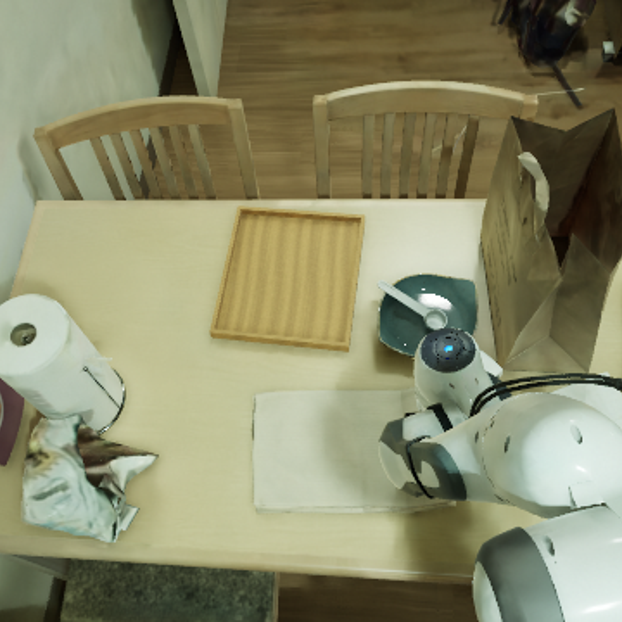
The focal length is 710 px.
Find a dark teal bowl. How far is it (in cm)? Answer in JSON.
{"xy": [418, 285], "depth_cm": 138.6}
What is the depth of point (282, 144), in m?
2.61
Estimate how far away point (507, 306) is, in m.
1.23
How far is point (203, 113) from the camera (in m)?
1.58
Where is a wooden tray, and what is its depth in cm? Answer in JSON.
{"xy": [310, 282], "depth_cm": 142.2}
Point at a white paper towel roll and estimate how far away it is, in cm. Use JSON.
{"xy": [63, 361], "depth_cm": 110.7}
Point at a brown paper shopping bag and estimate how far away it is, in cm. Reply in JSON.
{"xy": [548, 275], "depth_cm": 103.0}
